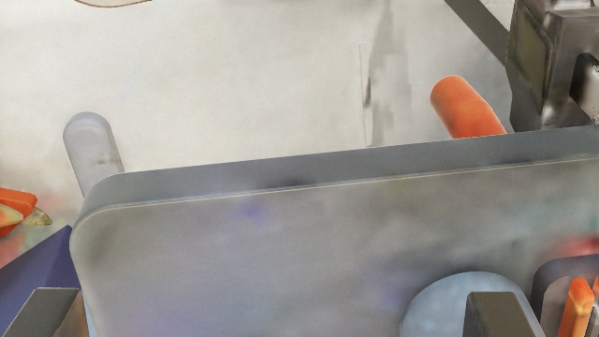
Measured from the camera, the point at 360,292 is 9 inches away.
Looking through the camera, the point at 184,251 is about 8 inches away.
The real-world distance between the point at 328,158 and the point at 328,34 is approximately 29 inches.
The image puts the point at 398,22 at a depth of 36 inches.
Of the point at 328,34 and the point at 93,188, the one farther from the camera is the point at 328,34.
